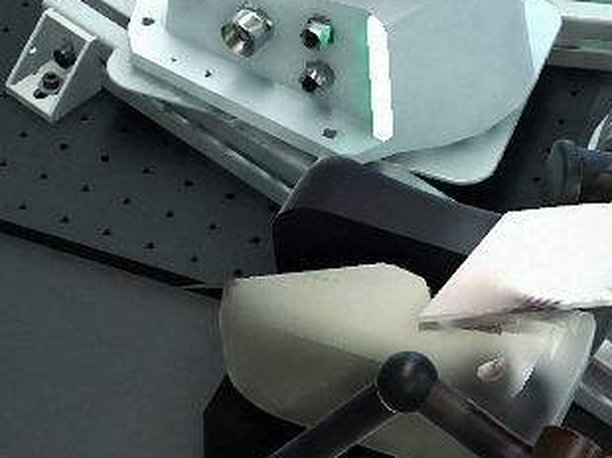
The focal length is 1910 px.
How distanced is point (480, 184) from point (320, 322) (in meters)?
0.269

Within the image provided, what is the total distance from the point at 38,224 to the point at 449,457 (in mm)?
296

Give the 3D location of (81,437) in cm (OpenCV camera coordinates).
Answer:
(-11.2, 10.4, 94.8)

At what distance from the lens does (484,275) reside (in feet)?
2.670

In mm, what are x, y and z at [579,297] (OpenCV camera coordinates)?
(117, 29, 813)

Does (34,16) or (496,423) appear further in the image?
(34,16)

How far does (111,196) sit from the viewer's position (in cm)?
104.7

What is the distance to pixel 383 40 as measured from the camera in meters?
0.951

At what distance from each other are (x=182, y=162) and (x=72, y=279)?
0.318 ft

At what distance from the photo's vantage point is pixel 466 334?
2.649 feet

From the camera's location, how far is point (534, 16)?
1.088 m

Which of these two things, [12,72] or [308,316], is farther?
[12,72]

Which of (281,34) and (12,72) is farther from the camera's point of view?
(12,72)

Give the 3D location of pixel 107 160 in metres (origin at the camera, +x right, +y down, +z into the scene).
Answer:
(-0.111, -0.038, 1.071)

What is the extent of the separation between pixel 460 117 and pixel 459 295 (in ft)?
0.696

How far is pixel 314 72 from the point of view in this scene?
3.231ft

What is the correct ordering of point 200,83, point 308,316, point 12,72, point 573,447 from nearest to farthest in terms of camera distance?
point 573,447
point 308,316
point 200,83
point 12,72

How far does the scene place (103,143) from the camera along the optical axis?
3.528ft

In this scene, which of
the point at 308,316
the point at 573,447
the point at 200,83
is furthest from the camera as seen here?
the point at 200,83

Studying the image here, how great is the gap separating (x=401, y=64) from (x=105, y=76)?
0.682 ft

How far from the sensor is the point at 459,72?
985 mm

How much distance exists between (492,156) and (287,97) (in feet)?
0.372

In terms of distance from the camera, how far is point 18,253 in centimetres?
103.2
